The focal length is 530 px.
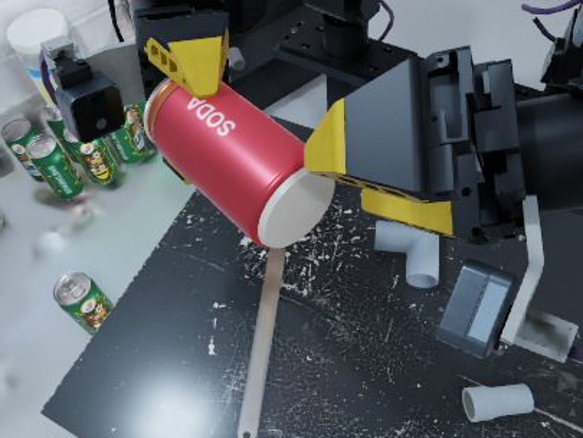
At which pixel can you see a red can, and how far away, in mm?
[246,182], 306 mm

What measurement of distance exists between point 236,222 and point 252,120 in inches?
2.54

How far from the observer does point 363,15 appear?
665 millimetres

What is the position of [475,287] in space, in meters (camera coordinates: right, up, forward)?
(0.084, -0.031, 0.244)

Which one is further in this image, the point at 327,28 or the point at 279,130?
the point at 327,28

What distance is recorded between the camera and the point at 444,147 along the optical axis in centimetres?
22.2

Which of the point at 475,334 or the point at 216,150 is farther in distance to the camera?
the point at 216,150

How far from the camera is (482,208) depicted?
0.905 ft

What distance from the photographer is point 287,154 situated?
307 millimetres

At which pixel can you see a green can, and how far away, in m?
(61,176), 0.899 m

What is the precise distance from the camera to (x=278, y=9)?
1.09 meters

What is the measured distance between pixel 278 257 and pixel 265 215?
30.5 cm

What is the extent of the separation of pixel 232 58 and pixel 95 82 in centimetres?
65.8

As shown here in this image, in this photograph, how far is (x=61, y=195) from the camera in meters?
0.94

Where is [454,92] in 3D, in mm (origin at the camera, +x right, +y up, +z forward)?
(70, 54, 232)

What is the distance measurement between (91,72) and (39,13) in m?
0.56

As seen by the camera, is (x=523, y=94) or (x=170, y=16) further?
(x=523, y=94)

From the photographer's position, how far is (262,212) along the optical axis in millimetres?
303

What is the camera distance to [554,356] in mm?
263
